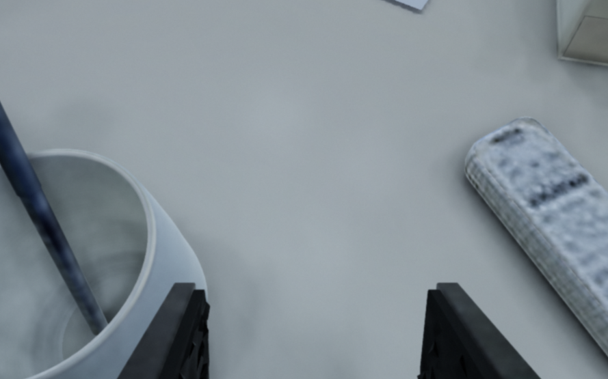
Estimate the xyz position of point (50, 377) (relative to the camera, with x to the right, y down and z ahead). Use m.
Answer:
(-0.069, 0.052, 0.128)

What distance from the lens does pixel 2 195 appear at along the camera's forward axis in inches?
6.89

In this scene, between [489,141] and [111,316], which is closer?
[111,316]

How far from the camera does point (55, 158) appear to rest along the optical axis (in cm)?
16.8

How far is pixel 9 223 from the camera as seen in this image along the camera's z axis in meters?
0.188

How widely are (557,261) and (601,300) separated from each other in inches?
0.94

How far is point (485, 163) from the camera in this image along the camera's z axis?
0.855 feet

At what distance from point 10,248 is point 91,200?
0.038 m

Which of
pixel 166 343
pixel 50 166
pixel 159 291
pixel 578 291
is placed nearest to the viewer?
pixel 166 343

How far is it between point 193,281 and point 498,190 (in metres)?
0.165

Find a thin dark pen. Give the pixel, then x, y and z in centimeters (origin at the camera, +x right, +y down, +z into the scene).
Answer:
[29,192], at (-9.7, 0.1, 16.4)

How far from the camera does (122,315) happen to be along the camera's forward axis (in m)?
0.136

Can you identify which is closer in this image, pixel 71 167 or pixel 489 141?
pixel 71 167

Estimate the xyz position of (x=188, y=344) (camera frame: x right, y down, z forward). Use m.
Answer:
(-0.018, 0.024, 0.074)

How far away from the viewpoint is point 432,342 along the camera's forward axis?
0.089 metres

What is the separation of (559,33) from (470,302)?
0.326 metres

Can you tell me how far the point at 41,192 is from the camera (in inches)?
6.65

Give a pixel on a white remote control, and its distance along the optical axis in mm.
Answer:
(598, 240), 236 mm

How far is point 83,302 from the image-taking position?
0.207m
